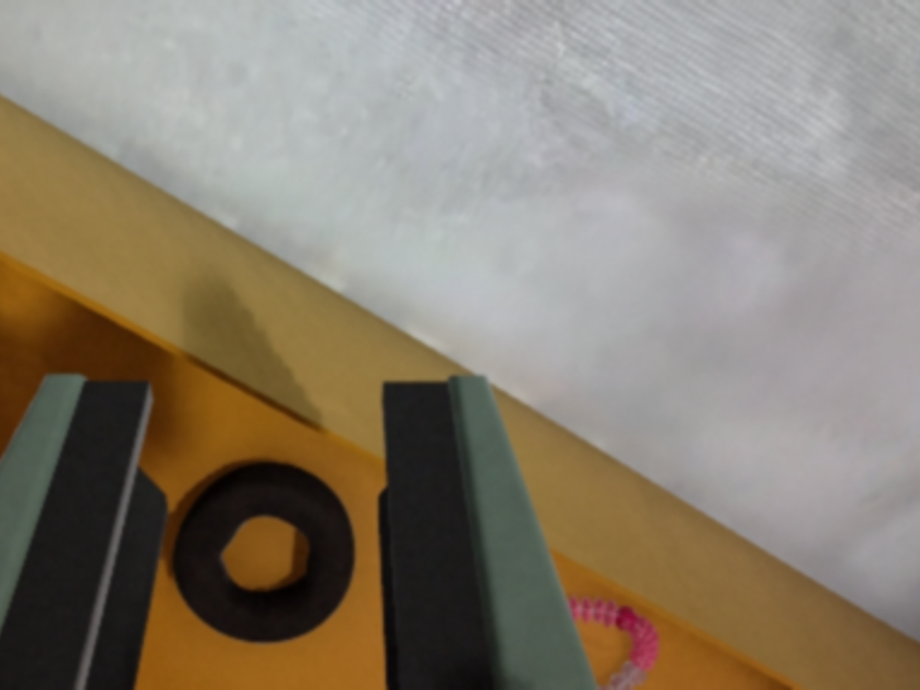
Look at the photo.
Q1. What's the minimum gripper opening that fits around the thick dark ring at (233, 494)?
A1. 1.7in

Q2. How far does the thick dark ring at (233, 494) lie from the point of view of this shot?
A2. 8.7in

